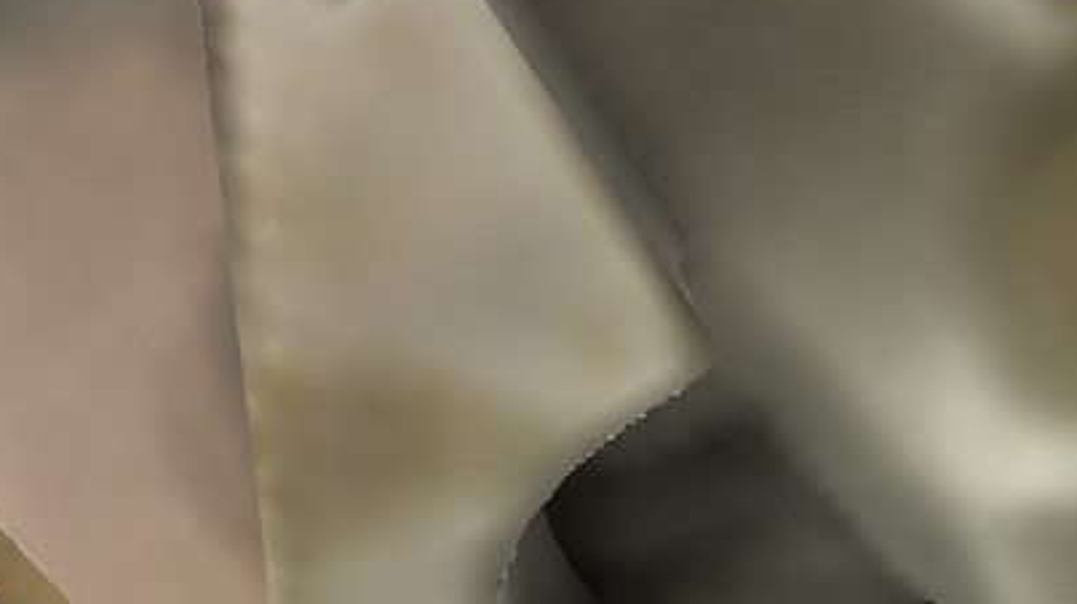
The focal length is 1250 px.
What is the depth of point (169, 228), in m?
0.198
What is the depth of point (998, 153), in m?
0.182
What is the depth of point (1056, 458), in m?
0.187
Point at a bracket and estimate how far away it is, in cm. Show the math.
Position in the image: (477, 260)
Edge pixels: (227, 237), (614, 190)
Apparent size = √((614 - 227)² + (237 - 190)²) = 390 px
True size ≈ 3.9 cm
Distance from the camera = focal length · true size / apparent size = 1250 · 3.9 / 390 = 12.5 cm
